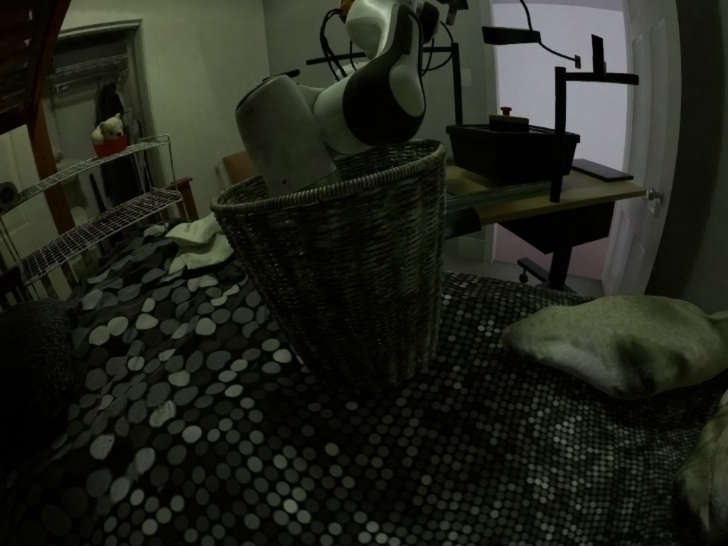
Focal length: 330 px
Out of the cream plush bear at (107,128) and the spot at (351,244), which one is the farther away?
cream plush bear at (107,128)

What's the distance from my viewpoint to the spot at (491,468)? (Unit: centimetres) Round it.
29

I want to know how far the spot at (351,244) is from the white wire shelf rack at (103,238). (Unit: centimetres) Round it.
80

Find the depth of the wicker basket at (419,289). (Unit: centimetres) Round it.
34

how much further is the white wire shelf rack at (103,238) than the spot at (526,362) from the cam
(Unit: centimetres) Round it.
27

